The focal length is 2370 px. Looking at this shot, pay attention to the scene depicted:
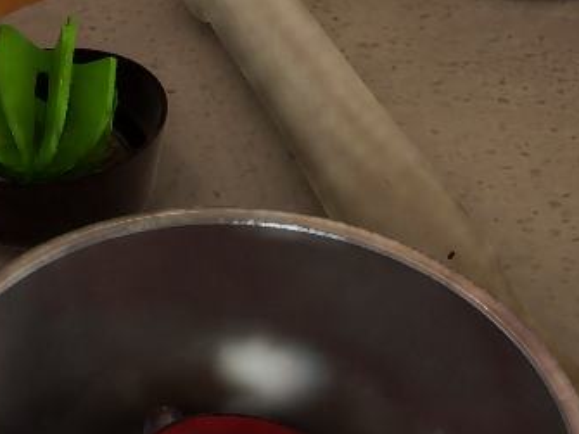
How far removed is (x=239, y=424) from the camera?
0.73 metres

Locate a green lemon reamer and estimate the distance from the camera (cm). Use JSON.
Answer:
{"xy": [4, 64], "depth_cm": 80.3}

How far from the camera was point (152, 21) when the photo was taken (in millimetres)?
926

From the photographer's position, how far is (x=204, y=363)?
751 millimetres

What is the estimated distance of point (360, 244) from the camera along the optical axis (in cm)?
73.0

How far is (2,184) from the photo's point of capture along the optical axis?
2.615 ft

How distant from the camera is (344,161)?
0.82 metres

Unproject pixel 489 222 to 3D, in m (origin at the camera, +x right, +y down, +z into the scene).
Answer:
(0.073, 0.002, 0.859)

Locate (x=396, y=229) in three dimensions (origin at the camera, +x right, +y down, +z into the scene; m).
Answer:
(0.036, 0.004, 0.797)

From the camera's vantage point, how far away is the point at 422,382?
737 millimetres

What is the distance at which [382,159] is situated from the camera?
0.82 meters
